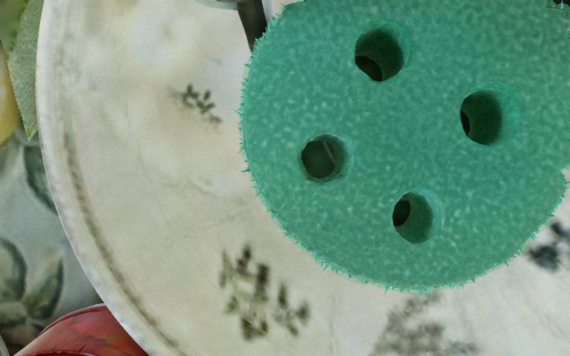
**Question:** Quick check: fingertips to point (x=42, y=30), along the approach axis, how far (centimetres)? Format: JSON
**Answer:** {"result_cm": 2.9}

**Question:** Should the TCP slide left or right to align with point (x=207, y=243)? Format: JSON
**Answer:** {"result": "left"}

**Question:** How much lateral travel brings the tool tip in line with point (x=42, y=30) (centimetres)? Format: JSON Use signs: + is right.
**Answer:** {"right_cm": -14.5}

